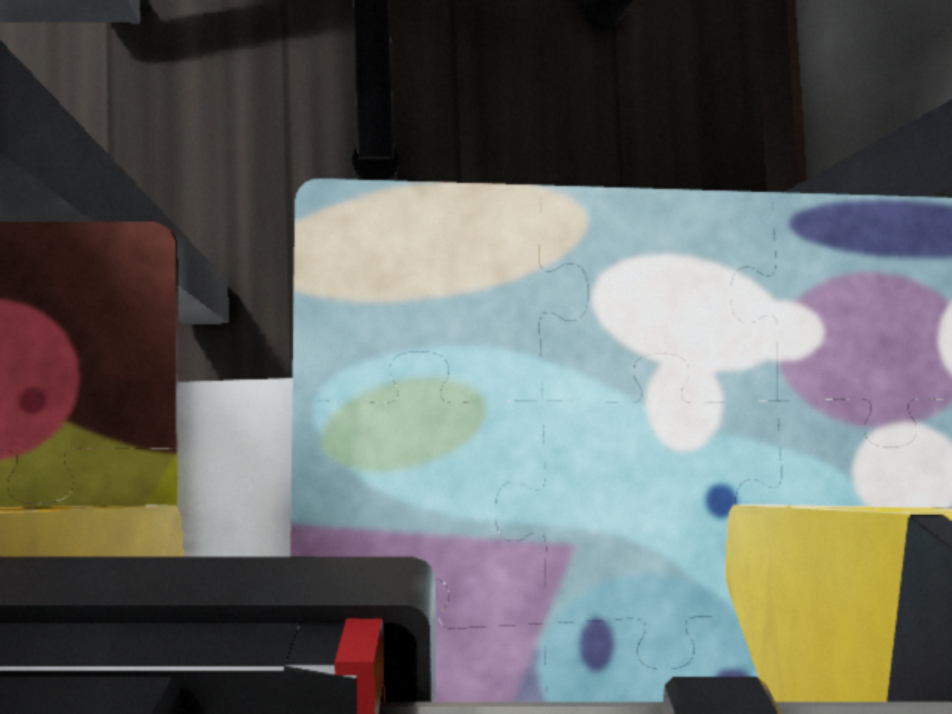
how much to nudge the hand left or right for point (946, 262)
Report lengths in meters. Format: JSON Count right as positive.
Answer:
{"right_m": 0.109}
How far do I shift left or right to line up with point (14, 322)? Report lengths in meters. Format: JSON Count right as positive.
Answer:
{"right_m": -0.088}
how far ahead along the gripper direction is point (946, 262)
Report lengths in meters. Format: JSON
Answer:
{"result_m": 0.058}
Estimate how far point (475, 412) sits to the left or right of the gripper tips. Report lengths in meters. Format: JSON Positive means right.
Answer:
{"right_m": 0.004}
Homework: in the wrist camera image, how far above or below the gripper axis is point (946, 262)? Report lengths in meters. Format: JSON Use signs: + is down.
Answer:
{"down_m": -0.041}
